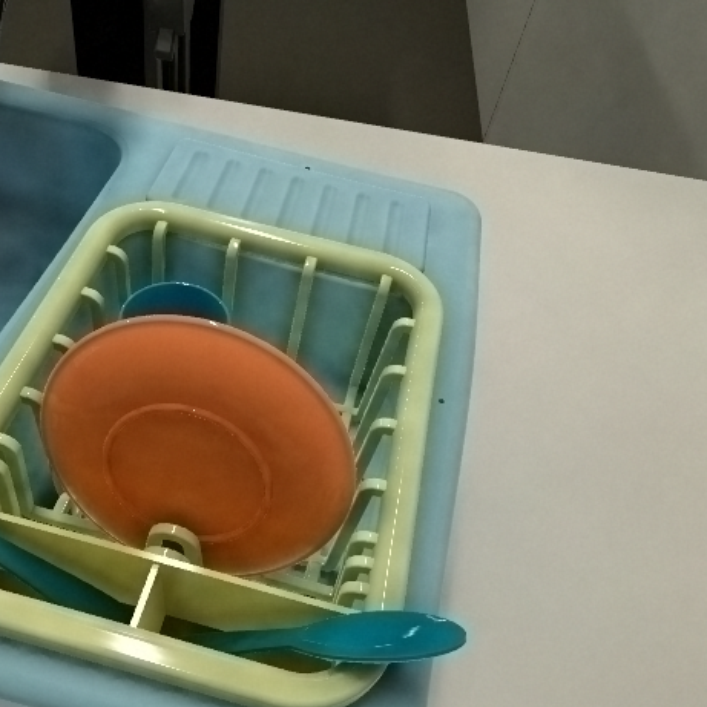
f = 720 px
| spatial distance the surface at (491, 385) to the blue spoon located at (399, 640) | 0.24 m. |
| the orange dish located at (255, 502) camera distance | 0.21 m. |
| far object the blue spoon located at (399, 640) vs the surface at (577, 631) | The surface at (577, 631). |
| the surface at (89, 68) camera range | 0.74 m. |
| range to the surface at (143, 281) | 0.31 m. |
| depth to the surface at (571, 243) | 0.51 m. |
